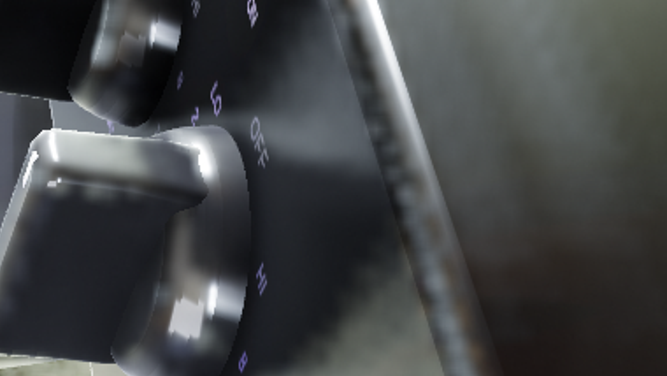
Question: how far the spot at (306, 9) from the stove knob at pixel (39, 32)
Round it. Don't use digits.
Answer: Nine centimetres

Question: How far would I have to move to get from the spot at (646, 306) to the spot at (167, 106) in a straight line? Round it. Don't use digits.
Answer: Fifteen centimetres

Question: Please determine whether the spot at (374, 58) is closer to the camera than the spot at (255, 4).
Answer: Yes

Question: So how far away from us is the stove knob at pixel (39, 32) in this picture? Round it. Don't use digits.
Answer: Thirty-eight centimetres

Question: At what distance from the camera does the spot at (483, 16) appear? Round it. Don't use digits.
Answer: Thirty centimetres

